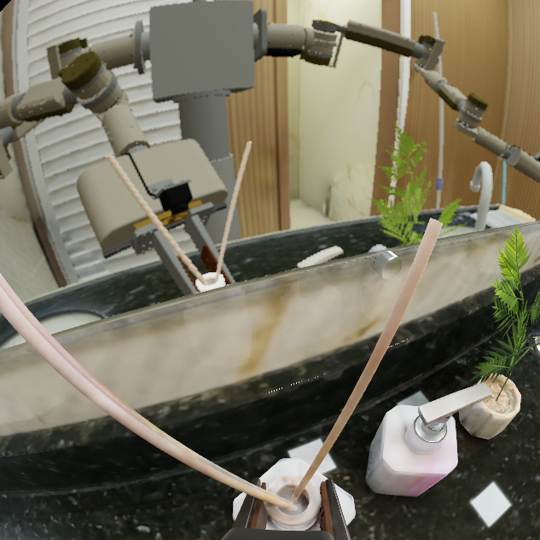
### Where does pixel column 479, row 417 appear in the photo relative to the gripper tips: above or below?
Above

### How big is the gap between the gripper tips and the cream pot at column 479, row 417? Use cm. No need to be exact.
20 centimetres

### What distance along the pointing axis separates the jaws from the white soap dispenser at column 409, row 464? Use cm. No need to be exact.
4 centimetres

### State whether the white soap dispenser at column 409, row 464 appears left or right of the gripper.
Right

